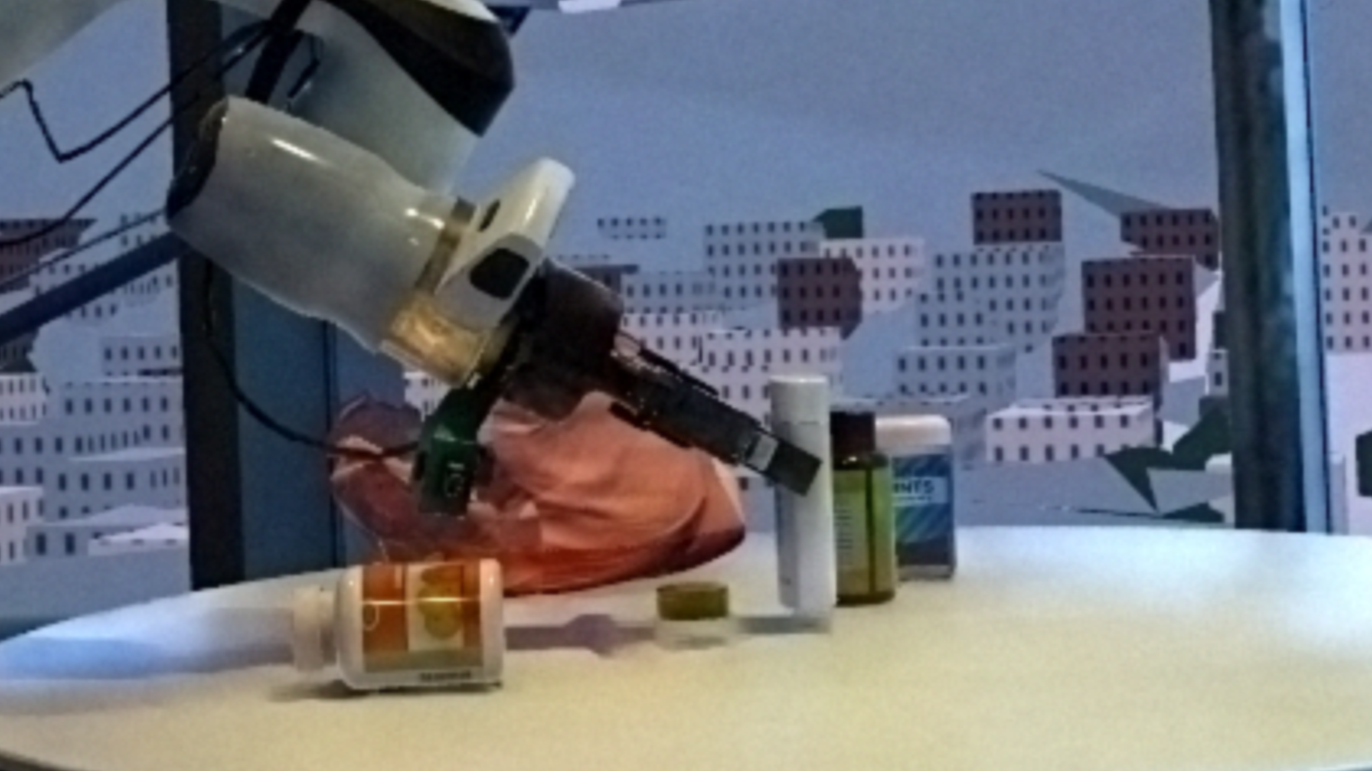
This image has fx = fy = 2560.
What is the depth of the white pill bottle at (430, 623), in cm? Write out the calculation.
Physical span ≈ 8.4 cm
Edges: (320, 629), (503, 620)
Apparent span = √((503 - 320)² + (629 - 620)²) = 183 px
Distance = focal length · physical span / apparent span = 2560 · 8.4 / 183 = 117.5 cm
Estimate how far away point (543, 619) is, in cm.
139.6
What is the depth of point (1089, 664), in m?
1.18
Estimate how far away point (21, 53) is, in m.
1.29
